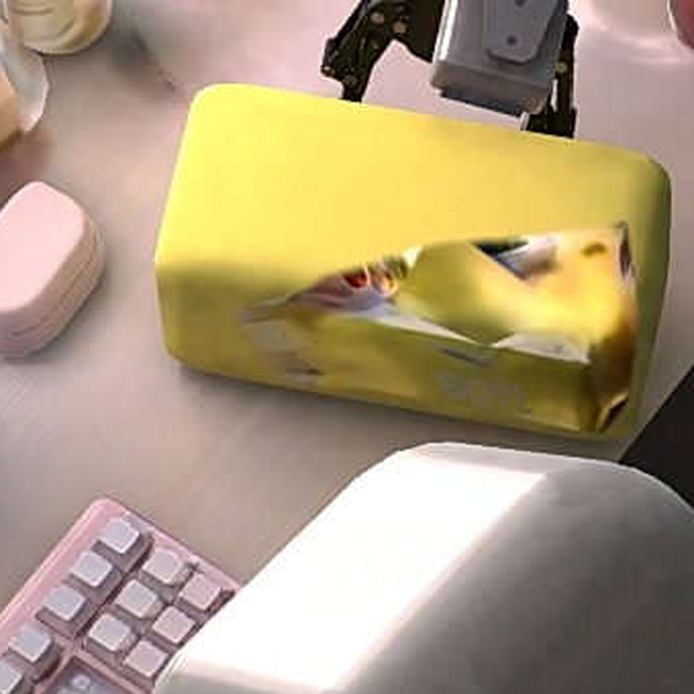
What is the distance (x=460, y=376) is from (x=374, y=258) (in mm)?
69

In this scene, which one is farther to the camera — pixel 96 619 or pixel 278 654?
pixel 96 619

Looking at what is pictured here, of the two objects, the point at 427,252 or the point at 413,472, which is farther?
the point at 427,252

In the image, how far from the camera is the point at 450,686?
1.387 metres

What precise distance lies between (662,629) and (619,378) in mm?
800

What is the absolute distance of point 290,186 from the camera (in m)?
2.211

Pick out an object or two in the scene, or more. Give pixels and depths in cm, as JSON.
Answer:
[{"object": "yellow block", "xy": [480, 239], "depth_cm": 219.6}, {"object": "pale pink earbud case", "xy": [35, 225], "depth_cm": 229.2}]

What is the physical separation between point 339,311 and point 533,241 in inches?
3.42

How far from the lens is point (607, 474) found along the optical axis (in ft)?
4.677

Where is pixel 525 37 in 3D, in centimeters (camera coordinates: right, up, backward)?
(7.0, 12.1, -205.7)

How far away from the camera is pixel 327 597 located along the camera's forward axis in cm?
144.4

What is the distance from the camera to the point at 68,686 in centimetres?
218.1

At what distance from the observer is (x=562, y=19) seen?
2.070 meters

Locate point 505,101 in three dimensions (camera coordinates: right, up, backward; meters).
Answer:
(0.062, 0.097, -2.066)

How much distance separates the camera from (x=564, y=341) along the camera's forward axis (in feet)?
7.174

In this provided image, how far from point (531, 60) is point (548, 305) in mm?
159

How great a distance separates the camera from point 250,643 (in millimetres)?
1449

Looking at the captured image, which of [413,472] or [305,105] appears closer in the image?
[413,472]
